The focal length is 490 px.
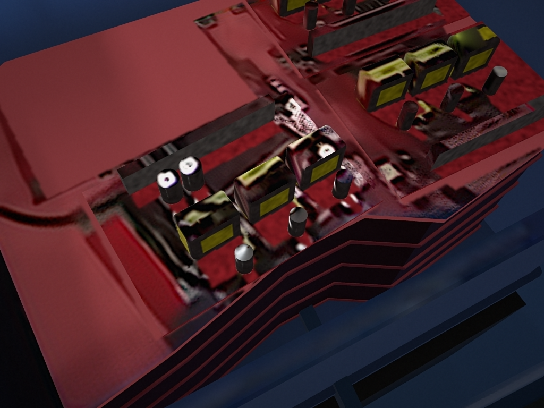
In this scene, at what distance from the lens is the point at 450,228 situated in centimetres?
44.3

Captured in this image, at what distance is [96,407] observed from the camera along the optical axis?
286 millimetres

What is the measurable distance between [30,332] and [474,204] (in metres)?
0.401

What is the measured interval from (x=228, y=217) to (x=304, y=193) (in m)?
0.071

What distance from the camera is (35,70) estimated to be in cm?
41.5

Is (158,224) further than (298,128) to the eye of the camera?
No

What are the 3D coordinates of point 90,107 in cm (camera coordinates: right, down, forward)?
(-14.7, -7.8, 39.8)

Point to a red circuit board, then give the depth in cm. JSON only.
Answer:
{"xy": [251, 180], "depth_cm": 32.9}

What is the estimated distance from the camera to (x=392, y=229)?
37.7 centimetres

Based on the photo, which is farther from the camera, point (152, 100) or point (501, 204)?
point (501, 204)

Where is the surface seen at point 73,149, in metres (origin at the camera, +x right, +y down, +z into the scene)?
(-0.152, -0.042, 0.376)

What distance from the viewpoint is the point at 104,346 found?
0.995ft

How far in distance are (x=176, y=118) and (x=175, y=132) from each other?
14 millimetres

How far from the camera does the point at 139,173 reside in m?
0.343

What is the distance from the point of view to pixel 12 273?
32.5 cm

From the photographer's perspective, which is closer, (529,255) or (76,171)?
(76,171)

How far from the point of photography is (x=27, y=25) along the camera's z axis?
0.413 meters

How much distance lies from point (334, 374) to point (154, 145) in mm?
239
